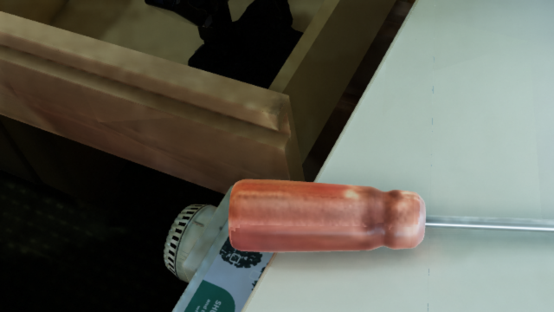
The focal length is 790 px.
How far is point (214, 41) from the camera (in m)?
0.706
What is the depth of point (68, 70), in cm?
67.8
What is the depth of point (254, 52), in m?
0.702
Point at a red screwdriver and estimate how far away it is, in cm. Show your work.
Location: (374, 210)
Edges: (391, 190), (391, 248)
Size in pixels = 248 - 190 = 58 px
True size ~ 2.6 cm
Depth = focal length * true size / size in pixels = 790 * 2.6 / 58 = 35.4 cm
